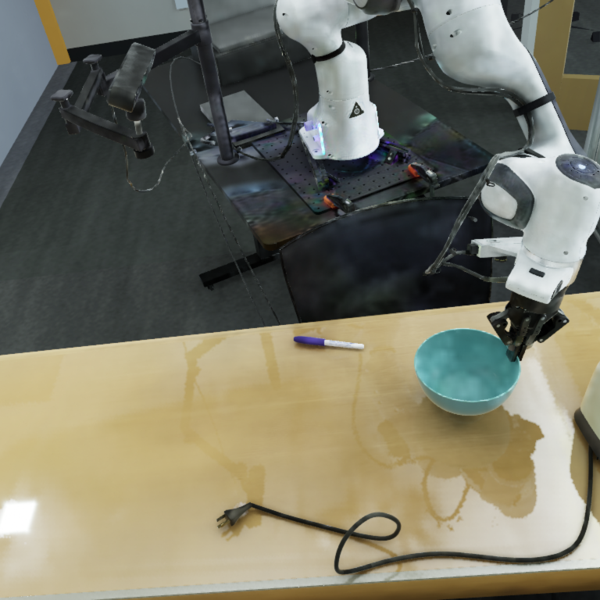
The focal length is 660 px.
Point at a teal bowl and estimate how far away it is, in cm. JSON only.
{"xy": [457, 367], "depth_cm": 119.1}
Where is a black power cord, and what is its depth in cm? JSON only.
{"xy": [233, 516], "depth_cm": 103.9}
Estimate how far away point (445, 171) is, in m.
1.520
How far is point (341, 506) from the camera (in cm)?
105.2
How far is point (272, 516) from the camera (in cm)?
105.8
